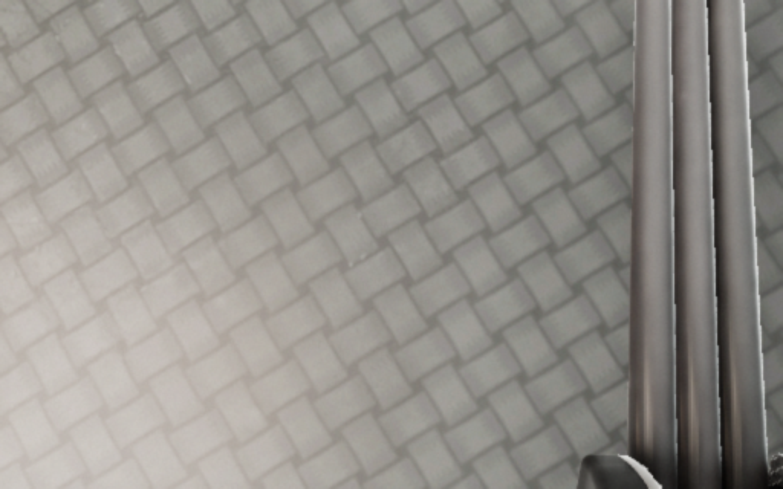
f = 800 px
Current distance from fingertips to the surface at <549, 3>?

11.3 centimeters

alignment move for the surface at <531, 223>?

left: 1.3 centimeters / up: 2.1 centimeters

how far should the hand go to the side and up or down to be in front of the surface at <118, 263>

left: 10.5 centimeters / up: 1.2 centimeters

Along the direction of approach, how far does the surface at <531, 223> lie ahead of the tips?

7.1 centimeters

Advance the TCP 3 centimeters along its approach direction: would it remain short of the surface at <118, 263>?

yes

